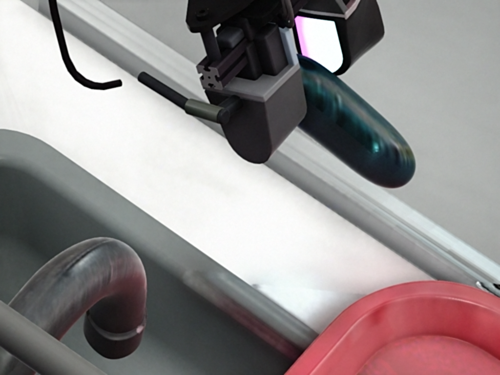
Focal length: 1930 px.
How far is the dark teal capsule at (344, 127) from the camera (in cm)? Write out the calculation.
Real size ≈ 2.5 cm
Endpoints: (327, 150), (366, 101)
Size in the image = sqrt((366 - 327)^2 + (150 - 101)^2) = 63 px
Depth = focal length * real size / size in the image = 1930 * 2.5 / 63 = 76.6 cm
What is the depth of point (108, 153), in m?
0.85
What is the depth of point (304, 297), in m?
0.81
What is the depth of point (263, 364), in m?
0.81
